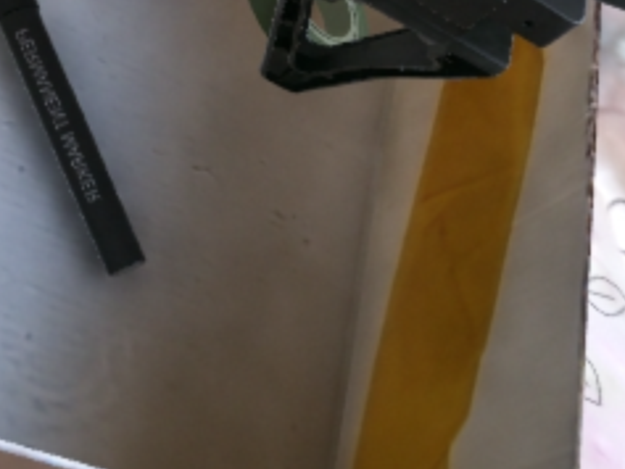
How far does the black marker at (106, 238) lie from the point of view of this shot, in cm? Tell me briefly.
=> It's 40.3 cm away.
How far does the camera sit from point (576, 40), in cm? Tell me briefly.
=> About 40.6 cm from the camera.
How far does point (77, 125) lie from the point of view of this shot, in cm? Tell me briefly.
=> Point (77, 125) sits about 40.8 cm away.
How far off is point (336, 19) from whoever took this picture, in cm? Tell me briefly.
=> Approximately 38.8 cm.
How far away does point (238, 422) sit from the point where this was shot, in cm? Tell me briefly.
=> About 42.0 cm from the camera.
Camera-to-point (212, 372) range, in cm? Tell me briefly.
=> The camera is 42.1 cm from point (212, 372).
